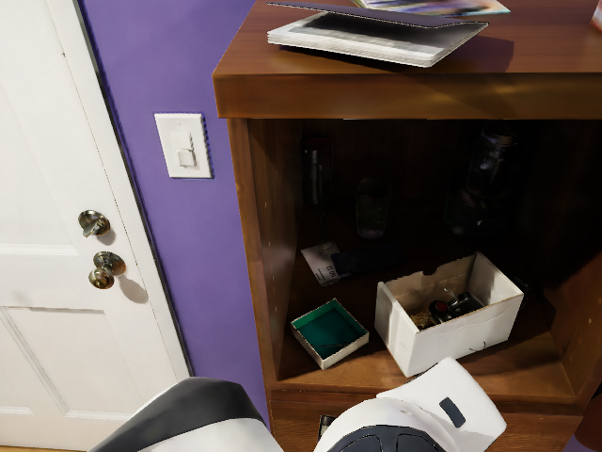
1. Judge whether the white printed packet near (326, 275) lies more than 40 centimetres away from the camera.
Yes.
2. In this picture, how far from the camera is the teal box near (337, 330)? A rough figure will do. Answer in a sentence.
The teal box near (337, 330) sits 61 centimetres from the camera.
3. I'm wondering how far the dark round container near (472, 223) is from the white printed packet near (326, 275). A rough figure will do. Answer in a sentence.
The straight-line distance between the white printed packet near (326, 275) and the dark round container near (472, 223) is 23 centimetres.
